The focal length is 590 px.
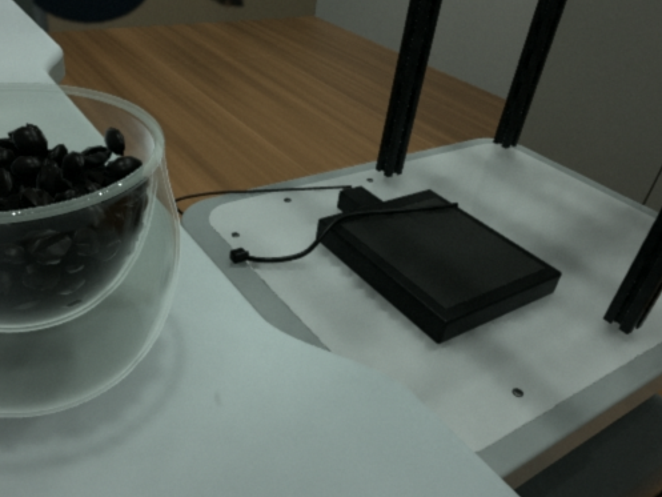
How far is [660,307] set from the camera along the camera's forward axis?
28.69 inches

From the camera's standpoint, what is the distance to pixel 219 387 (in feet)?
0.64

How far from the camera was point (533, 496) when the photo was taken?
792 millimetres

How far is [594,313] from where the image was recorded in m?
0.70

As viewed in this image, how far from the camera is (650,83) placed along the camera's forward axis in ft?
5.19

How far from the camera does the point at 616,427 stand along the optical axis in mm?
917

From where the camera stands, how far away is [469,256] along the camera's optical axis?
27.55 inches

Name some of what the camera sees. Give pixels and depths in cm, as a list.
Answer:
- clear coffee cup (8, 316): 13.7 cm

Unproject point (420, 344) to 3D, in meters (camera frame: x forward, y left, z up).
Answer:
(0.610, -0.090, -0.098)

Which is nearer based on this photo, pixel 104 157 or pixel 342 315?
pixel 104 157

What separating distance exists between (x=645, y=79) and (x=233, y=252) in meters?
1.36

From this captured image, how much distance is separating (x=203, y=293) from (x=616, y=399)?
0.50 meters

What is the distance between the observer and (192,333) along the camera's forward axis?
0.21 m

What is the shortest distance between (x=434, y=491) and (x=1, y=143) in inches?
6.83

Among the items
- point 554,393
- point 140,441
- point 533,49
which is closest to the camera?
point 140,441

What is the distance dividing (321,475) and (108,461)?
63 millimetres

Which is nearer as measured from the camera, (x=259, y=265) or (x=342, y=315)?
(x=342, y=315)

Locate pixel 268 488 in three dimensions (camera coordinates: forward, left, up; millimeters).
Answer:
(167, 18, -69)
